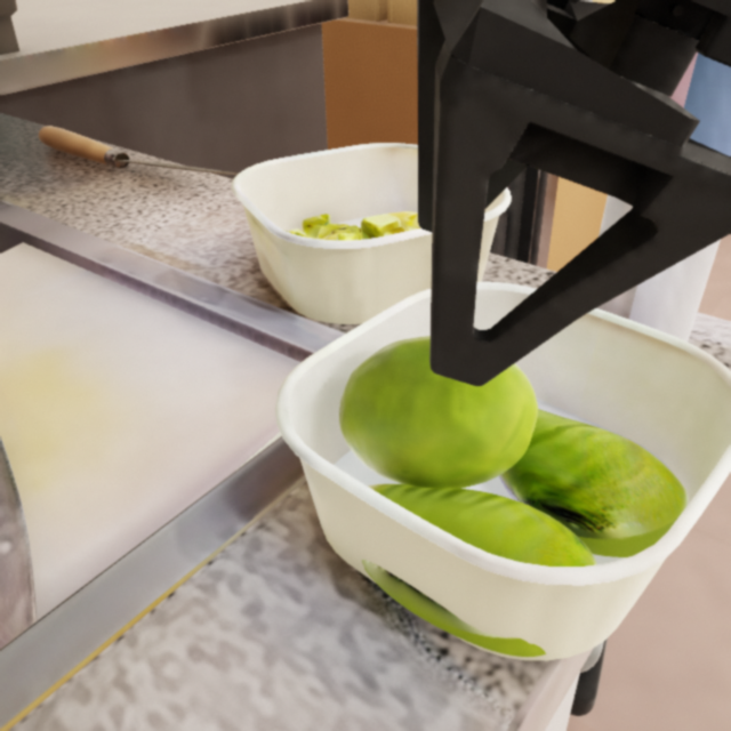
As the crow flies, the surface at [50, 500] to the small knife near [55, 139] is 16 inches.
Looking at the small knife near [55, 139] and the surface at [50, 500], the one further back is the small knife near [55, 139].
From the viewpoint of this photo, the surface at [677, 410] is 11 inches away.
In camera coordinates, the surface at [685, 190] has a depth of 5 inches.
